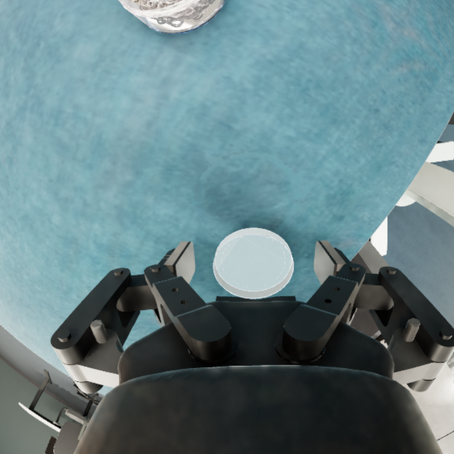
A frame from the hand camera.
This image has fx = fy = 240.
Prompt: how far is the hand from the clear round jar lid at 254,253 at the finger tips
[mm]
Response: around 22 mm

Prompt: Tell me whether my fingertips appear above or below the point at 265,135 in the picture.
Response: below

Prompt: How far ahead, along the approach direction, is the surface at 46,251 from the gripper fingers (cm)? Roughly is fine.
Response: around 2 cm

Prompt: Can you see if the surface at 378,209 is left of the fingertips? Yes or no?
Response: no

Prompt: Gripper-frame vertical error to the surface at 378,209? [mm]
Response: up by 27 mm

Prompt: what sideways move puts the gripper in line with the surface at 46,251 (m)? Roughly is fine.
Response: left by 0.22 m

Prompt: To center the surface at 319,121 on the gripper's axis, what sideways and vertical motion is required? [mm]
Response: right by 41 mm, up by 86 mm

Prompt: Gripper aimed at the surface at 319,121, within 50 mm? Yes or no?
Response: no

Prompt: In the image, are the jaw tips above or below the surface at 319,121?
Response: below

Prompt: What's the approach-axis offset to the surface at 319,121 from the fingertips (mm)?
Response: around 8 mm

